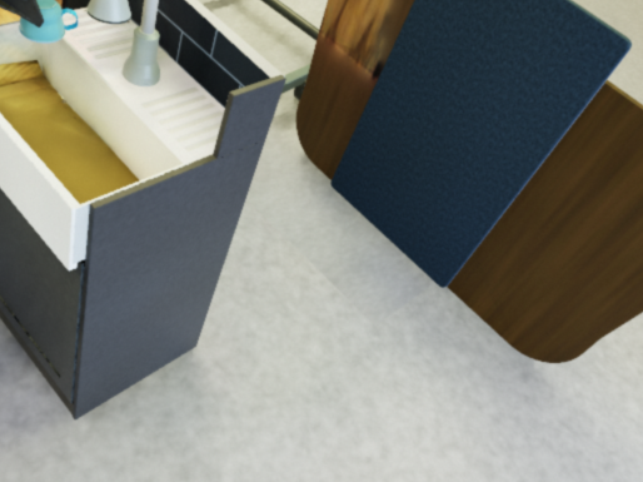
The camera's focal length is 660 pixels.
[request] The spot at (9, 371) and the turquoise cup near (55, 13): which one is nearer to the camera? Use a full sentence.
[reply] Between the spot at (9, 371) and the turquoise cup near (55, 13), the one closer to the camera is the turquoise cup near (55, 13).
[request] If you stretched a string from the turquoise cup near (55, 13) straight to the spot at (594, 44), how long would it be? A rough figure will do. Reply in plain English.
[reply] Straight-line distance, the turquoise cup near (55, 13) to the spot at (594, 44): 34 in.
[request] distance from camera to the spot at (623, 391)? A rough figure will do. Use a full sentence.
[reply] The camera is separated from the spot at (623, 391) by 62 in.
